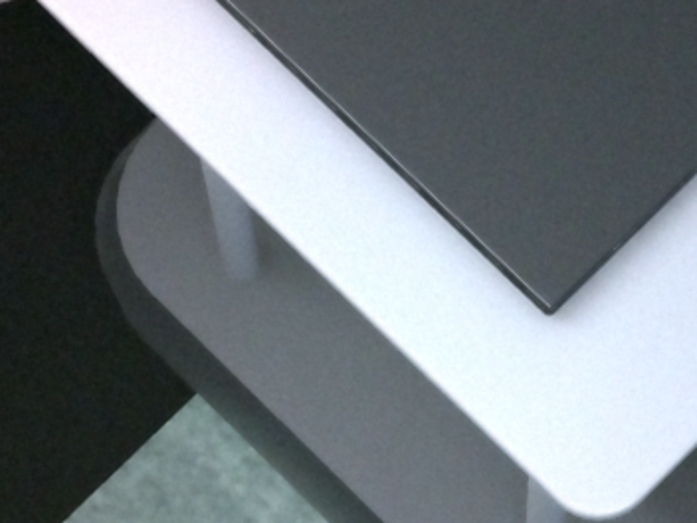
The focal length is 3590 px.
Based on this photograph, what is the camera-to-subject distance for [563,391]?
1860 mm

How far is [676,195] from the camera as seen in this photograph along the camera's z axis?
1885mm

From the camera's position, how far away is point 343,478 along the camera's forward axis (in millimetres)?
2494

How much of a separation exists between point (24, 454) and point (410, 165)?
89.3 centimetres

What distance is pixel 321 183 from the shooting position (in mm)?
1901

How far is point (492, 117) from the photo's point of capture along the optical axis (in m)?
1.884

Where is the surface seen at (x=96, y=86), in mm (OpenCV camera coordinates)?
(-195, -135, 2784)

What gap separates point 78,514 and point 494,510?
1.220 ft

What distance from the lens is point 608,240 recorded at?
186.1cm

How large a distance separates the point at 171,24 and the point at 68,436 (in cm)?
82.7

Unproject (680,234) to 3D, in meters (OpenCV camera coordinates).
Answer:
(0.174, -0.014, 1.879)

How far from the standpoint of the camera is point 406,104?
1.890 m

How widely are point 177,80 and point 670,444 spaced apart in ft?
1.079

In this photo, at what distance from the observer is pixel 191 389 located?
8.896 ft

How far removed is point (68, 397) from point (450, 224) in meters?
0.881

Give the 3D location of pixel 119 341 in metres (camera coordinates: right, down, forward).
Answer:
(-0.173, 0.061, 2.726)

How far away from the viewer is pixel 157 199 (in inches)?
100.76

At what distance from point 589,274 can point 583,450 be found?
0.092 meters
